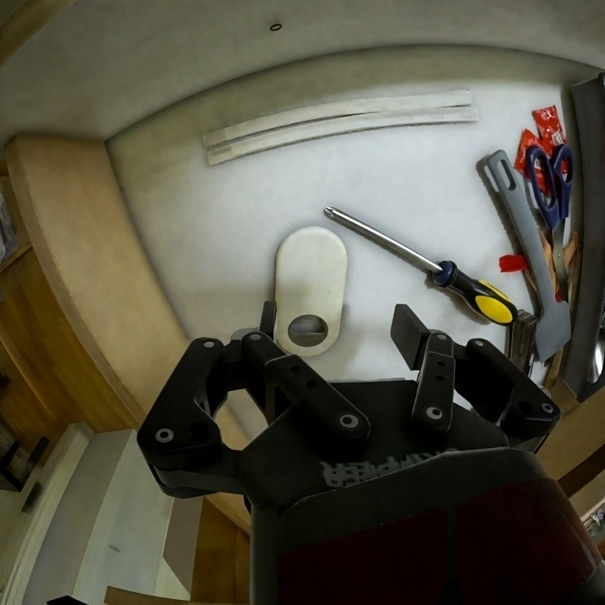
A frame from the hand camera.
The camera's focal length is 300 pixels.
Give the vertical distance between the gripper's pointing direction and the white strip at (x=353, y=120) in the hand-mounted camera view. In centimeters, please. Round it.
12 cm up
Sideways distance, fingertips to the white strip at (x=353, y=120)? In centimeters, please. Round it.
2 cm right
Distance from the jaw tips to the yellow black screwdriver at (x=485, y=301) along the approach axis? In centimeters, please. Round it.
around 3 cm
What distance separates the off-white strip at (x=350, y=106) from the camera? In centimeters, please. Round it.
around 17 cm
In the wrist camera's image, what's the vertical gap between the sauce sachet at (x=529, y=137) and the gripper's pointing direction? In centimeters, please. Round it.
13 cm up
Report the distance the white strip at (x=353, y=120) lies ahead of the fingertips along the gripper's heading. In centimeters, please. Round it.
around 5 cm
